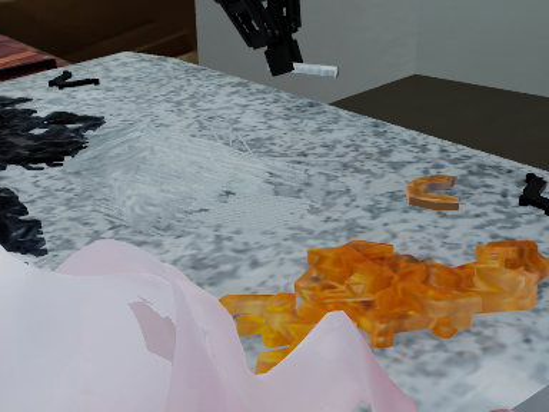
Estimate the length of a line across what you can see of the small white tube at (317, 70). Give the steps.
Physical span ≈ 3.2 cm
Edges: (294, 68), (338, 72)
Span in the image = √((338 - 294)² + (72 - 68)²) = 44 px
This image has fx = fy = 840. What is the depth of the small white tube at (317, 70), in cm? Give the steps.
Depth = focal length · physical span / span in the image = 840 · 3.2 / 44 = 61.1 cm
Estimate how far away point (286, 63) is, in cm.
59.0
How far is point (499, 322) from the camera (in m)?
0.358
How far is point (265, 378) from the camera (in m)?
0.189
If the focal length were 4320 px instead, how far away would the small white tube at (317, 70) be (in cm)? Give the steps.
Depth = focal length · physical span / span in the image = 4320 · 3.2 / 44 = 314.2 cm
